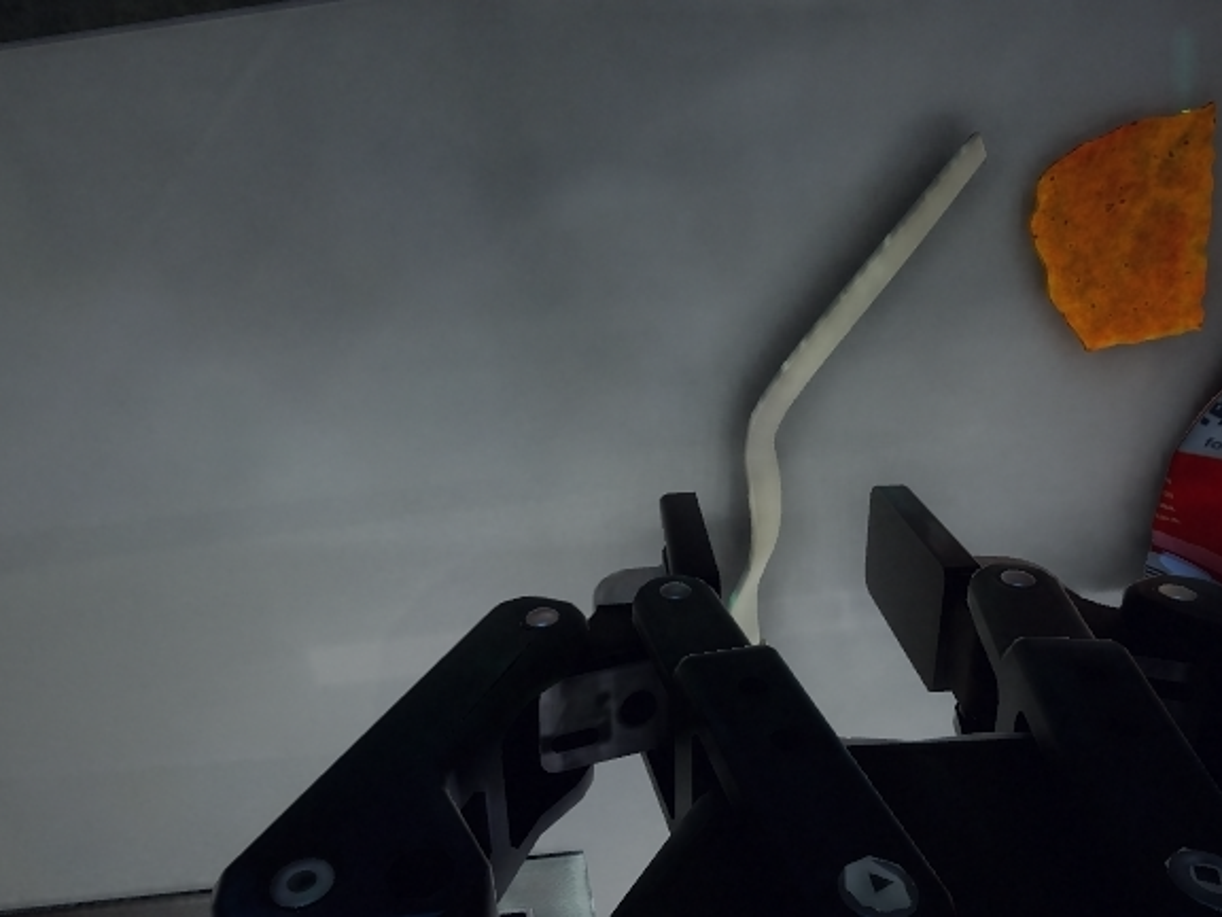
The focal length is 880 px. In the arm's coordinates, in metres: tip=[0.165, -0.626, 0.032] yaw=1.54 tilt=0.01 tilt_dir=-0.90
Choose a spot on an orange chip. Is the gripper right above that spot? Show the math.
Orange chip: at (1129, 247)
Where the gripper would land: (762, 497)
Gap right in the image ≈ 0.072 m
Gap up in the image ≈ 0.048 m
Image right, in the arm's axes = (cos(yaw), sin(yaw)) = (cos(1.54), sin(1.54)) = (0.031, 1.000)
Image up, in the arm's axes = (-sin(yaw), cos(yaw)) = (-1.000, 0.031)
Move = gap right × image right + gap up × image up = 0.072 × (0.031, 1.000) + 0.048 × (-1.000, 0.031) = (-0.046, 0.073) m
New position = tip + move = (0.165, -0.626) + (-0.046, 0.073) = (0.119, -0.553) m
Length of the move = √((-0.046)² + 0.073²) = 0.086 m
Lined up (within 0.02 m)? 0.086 ≥ 0.02, so no
